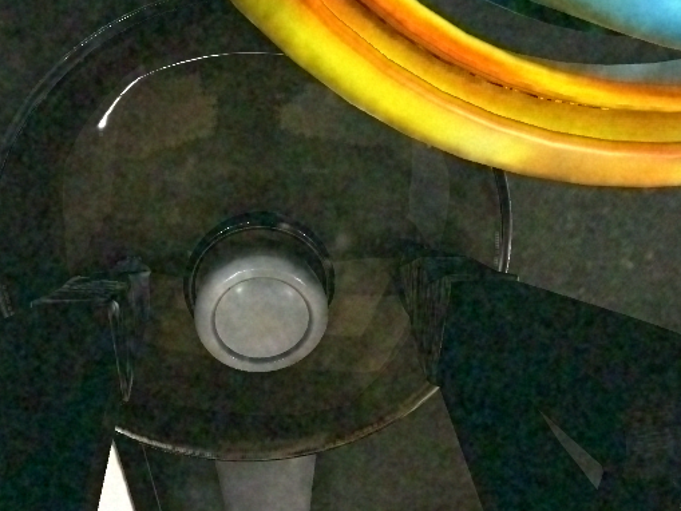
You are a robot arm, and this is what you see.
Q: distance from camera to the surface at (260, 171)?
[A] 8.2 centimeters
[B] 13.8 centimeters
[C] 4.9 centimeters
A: [B] 13.8 centimeters
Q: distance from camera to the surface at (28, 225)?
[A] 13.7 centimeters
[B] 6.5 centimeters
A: [A] 13.7 centimeters
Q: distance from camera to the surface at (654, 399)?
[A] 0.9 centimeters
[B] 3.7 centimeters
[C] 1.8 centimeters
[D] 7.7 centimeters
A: [D] 7.7 centimeters
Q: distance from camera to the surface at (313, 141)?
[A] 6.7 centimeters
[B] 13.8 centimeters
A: [B] 13.8 centimeters
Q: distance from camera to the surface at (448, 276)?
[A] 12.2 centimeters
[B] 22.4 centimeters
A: [A] 12.2 centimeters
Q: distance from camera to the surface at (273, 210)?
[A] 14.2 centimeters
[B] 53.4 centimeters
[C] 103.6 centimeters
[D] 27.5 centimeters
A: [A] 14.2 centimeters
